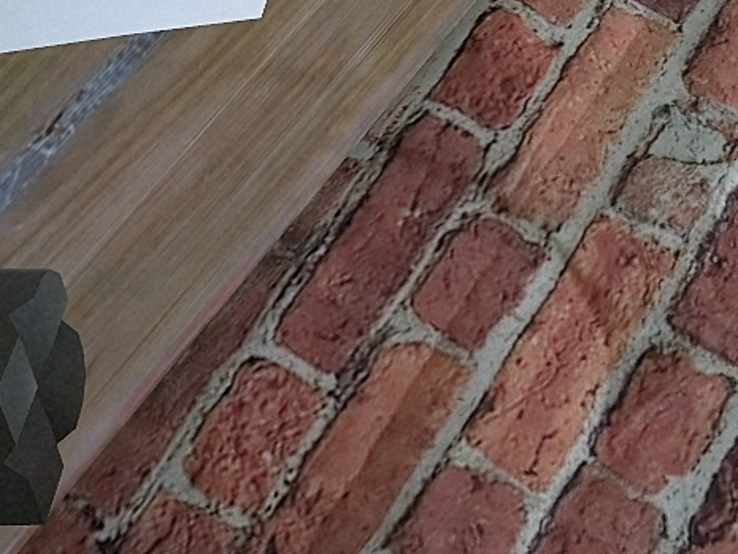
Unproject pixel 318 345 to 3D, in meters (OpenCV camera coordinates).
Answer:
(-0.031, 0.042, 0.733)

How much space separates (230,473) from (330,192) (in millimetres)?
197

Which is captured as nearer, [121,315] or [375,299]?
[121,315]

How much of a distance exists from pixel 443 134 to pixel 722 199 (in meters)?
0.187

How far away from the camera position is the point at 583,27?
80.2 centimetres

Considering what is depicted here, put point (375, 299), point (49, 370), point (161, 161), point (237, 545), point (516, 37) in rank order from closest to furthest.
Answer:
point (49, 370), point (161, 161), point (237, 545), point (375, 299), point (516, 37)

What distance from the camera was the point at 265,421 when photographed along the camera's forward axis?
718 mm

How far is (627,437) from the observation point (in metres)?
0.709

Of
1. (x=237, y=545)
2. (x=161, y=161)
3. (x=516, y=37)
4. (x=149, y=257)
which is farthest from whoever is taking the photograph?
(x=516, y=37)

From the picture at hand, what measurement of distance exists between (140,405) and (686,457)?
0.336 m

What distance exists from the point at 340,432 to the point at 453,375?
0.076 meters

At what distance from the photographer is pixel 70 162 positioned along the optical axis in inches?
20.07

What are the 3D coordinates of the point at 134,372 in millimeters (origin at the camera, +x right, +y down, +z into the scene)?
(-134, 54, 689)

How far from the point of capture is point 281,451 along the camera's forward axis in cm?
71.1

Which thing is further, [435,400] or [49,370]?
[435,400]

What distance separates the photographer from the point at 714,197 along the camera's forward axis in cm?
74.5

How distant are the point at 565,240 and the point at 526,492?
16.4 centimetres

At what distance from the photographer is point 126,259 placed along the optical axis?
23.68 inches

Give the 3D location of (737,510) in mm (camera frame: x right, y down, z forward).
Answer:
(217, 138, 688)

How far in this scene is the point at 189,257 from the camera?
2.171 feet

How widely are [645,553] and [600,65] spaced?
322 millimetres

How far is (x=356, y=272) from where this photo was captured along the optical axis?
74.9 cm

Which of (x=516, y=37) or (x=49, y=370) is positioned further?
(x=516, y=37)
